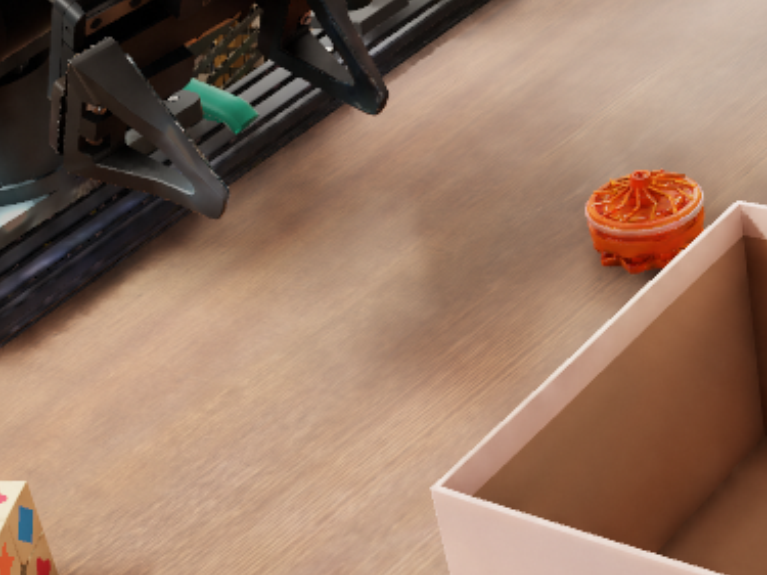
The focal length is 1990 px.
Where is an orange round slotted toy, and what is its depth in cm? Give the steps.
Pixel: (653, 232)
Opposite edges: (589, 233), (703, 206)
Apparent size = sqrt((703 - 589)^2 + (233 - 206)^2) = 117 px
Physical size: about 5.1 cm
Depth = focal length * physical size / apparent size = 1990 * 5.1 / 117 = 86.7 cm
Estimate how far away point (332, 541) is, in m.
0.770
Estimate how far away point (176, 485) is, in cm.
82.4
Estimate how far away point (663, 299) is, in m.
0.680
